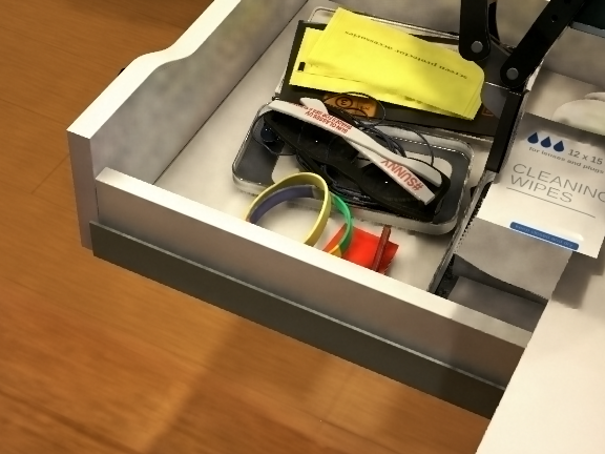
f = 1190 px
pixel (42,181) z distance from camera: 164.0 centimeters
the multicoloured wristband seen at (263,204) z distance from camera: 76.4 centimeters
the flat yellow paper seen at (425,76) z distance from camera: 84.8 centimeters
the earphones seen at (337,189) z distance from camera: 77.4 centimeters
